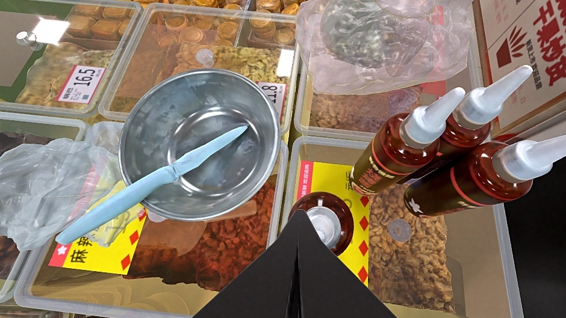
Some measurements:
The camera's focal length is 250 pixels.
forward gripper travel left to the sauce bottle seen at 444,193 - 108 millimetres
fingertip-nearest of the spot at pixel 123,134, the spot at pixel 227,198 - The spot at pixel 227,198
TCP lateral offset to the sauce bottle seen at 444,193 - Right 138 millimetres
